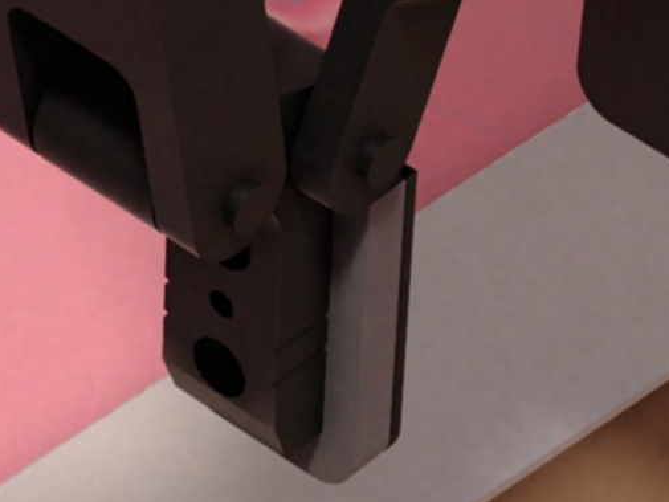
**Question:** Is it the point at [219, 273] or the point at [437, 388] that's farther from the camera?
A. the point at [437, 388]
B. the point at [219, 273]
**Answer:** A

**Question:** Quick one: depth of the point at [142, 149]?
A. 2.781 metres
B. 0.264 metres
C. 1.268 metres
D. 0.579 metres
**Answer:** D

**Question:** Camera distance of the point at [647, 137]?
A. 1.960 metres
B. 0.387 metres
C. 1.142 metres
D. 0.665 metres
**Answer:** D

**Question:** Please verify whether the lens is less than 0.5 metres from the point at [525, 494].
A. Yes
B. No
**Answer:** B

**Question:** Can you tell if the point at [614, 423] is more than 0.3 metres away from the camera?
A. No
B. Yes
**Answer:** B

